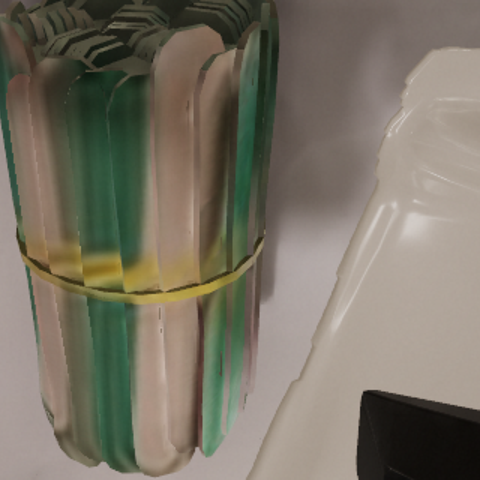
offset from gripper axis to the spot at (176, 446) ... Right by 19mm, down by 32mm.
wrist-cam end effector alignment to the spot at (135, 258) ... Right by 10mm, up by 18mm.
gripper move toward the spot at (119, 273) ... Right by 7mm, up by 14mm, forward by 38mm.
